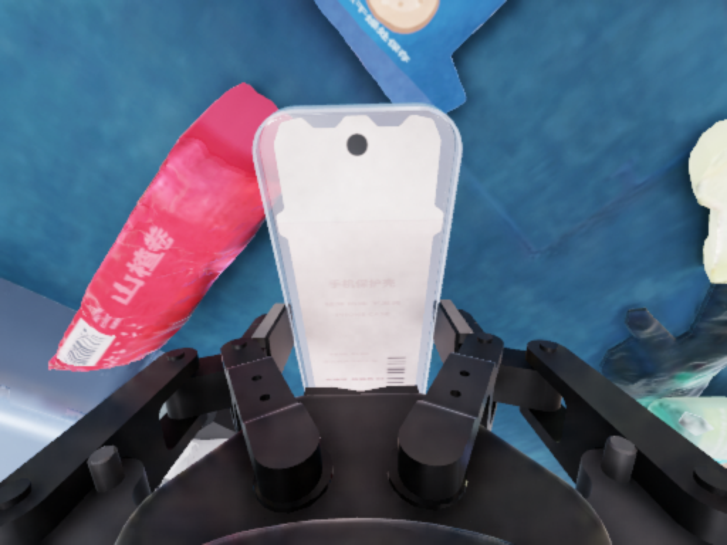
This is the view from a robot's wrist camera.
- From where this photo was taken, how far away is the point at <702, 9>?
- 160 mm
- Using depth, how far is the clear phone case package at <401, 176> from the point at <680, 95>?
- 193 mm
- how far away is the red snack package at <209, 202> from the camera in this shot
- 149 mm
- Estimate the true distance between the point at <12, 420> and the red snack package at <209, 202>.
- 338 mm
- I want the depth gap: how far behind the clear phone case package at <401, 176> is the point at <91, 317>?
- 78 mm
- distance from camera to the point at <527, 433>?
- 394 mm
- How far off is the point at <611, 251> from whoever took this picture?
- 243 mm
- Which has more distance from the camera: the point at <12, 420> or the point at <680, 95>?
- The point at <12, 420>
